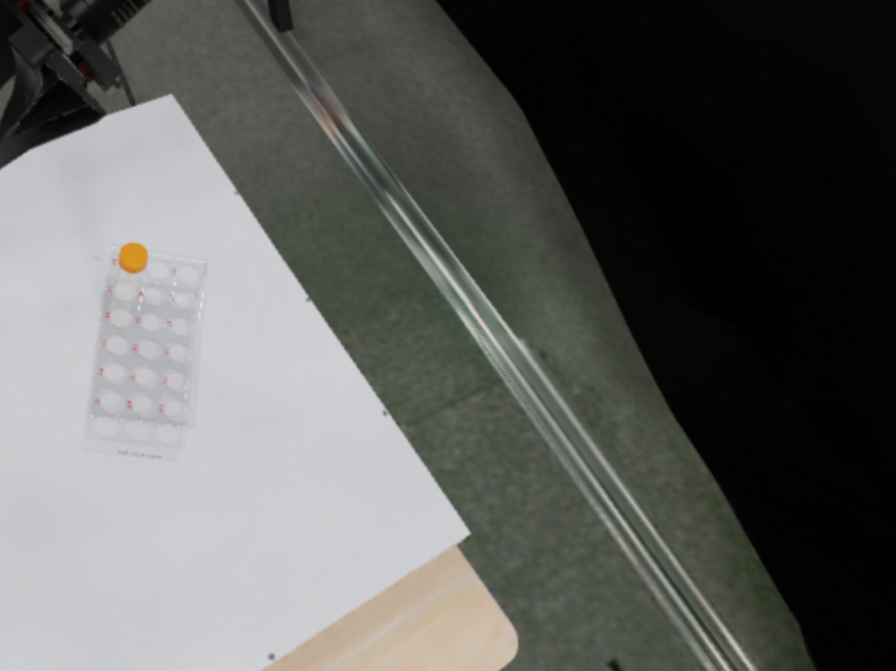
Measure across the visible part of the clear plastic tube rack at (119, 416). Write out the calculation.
Real size ≈ 16.7 cm
Edges: (135, 463), (162, 252)
Apparent size = √((162 − 135)² + (463 − 252)²) = 213 px
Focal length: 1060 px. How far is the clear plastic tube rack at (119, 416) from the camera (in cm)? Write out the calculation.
Depth = focal length × real size ÷ apparent size = 1060 × 16.7 ÷ 213 = 83.1 cm
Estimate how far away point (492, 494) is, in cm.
169.6
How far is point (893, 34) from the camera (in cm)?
118.1
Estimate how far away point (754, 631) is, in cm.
171.9
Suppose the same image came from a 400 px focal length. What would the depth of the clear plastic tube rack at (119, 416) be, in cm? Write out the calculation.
Depth = focal length × real size ÷ apparent size = 400 × 16.7 ÷ 213 = 31.4 cm
